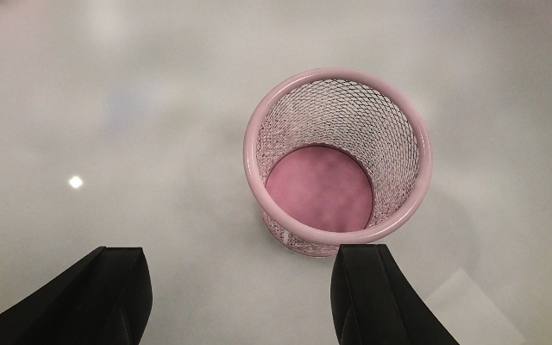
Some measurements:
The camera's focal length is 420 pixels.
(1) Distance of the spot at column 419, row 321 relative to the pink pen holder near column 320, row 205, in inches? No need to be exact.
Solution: 8 inches
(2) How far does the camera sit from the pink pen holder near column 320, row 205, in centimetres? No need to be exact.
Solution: 28 centimetres
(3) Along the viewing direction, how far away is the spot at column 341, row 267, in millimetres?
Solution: 104 millimetres
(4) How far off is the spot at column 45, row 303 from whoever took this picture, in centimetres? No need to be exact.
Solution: 8 centimetres
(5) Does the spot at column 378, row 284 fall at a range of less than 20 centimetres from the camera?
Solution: Yes
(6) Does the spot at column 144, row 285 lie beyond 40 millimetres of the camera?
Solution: Yes
